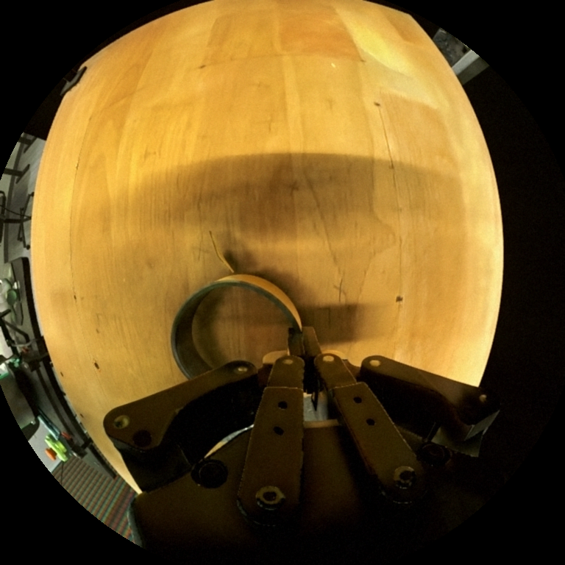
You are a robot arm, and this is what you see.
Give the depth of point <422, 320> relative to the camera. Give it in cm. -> Roughly 13.7cm.
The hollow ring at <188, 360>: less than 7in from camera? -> yes
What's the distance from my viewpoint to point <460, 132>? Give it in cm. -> Roughly 11.0cm.
